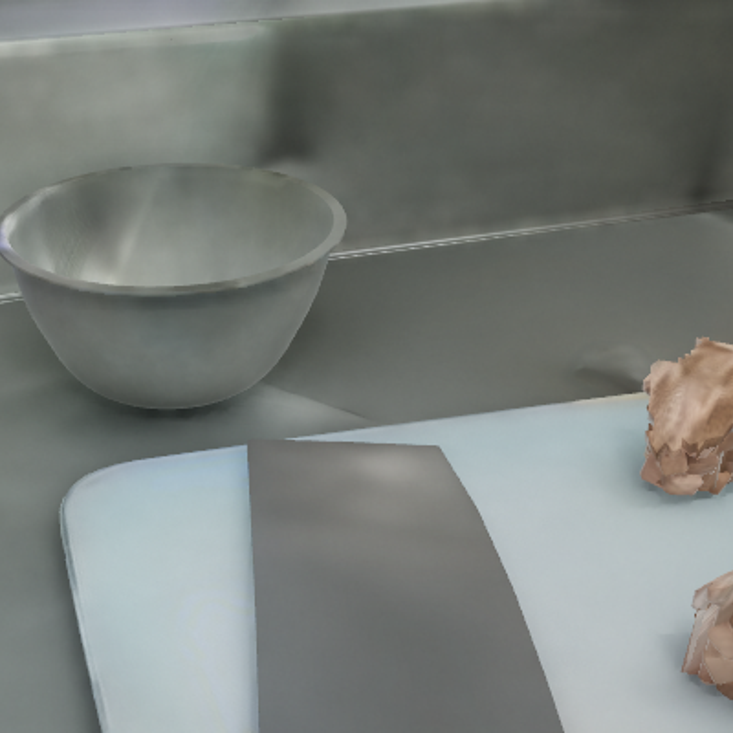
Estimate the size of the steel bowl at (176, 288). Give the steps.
Real span ≈ 13.5 cm
Opposite edges: (18, 285), (318, 285)
Span in the image = 318 - 18 = 300 px
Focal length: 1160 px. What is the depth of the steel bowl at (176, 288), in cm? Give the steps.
Distance = focal length × real span / span in the image = 1160 × 13.5 / 300 = 52.2 cm
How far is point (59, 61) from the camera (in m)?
0.623
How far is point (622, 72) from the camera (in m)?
0.719
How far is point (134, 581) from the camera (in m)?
0.416
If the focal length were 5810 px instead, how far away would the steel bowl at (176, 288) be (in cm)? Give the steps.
Distance = focal length × real span / span in the image = 5810 × 13.5 / 300 = 261.4 cm
